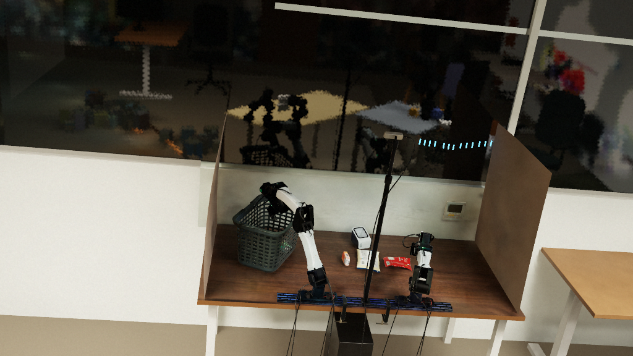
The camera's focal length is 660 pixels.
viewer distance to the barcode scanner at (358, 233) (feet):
12.9
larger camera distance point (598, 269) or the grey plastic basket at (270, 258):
point (598, 269)
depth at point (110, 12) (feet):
11.4
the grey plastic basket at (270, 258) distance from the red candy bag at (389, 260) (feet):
2.4
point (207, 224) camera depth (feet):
10.3
